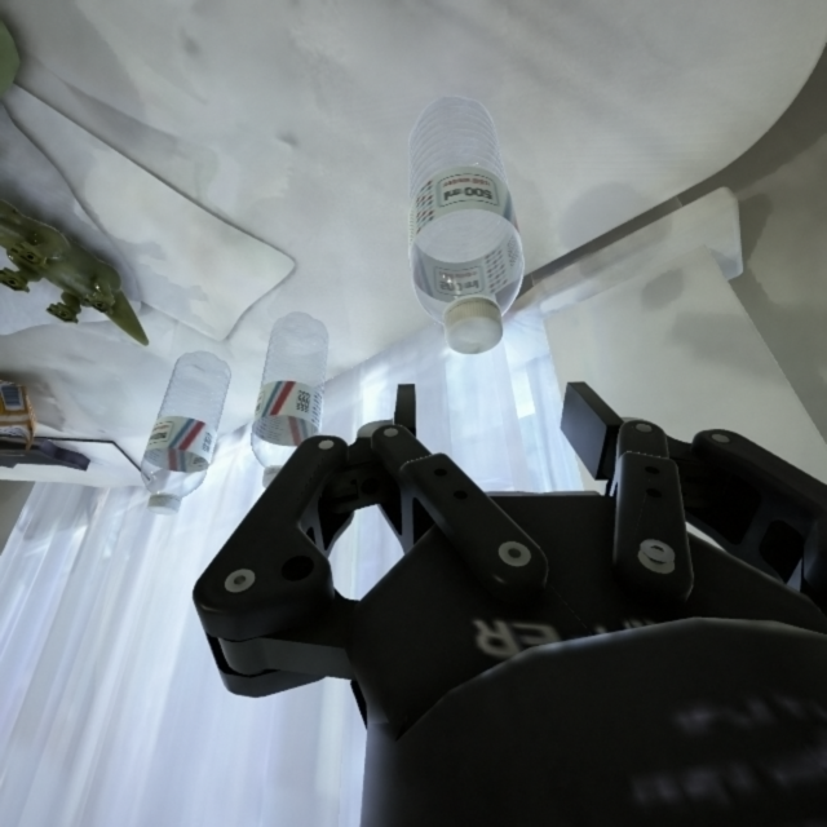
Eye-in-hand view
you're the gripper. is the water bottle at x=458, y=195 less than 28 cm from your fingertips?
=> yes
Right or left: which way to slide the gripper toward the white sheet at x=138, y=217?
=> left
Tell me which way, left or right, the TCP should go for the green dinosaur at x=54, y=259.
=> left
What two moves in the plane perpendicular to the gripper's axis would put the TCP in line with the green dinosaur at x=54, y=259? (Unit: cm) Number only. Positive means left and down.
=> (+32.8, -3.3)
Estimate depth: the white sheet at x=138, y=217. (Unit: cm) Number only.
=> 34.8
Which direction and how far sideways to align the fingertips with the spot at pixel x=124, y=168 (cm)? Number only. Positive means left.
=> +25.2
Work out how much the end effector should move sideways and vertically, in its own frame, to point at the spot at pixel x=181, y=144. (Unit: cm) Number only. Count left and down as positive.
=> (+20.2, -11.3)
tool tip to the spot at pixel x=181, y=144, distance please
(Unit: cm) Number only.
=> 31.0
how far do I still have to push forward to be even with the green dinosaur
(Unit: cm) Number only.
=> 20.7
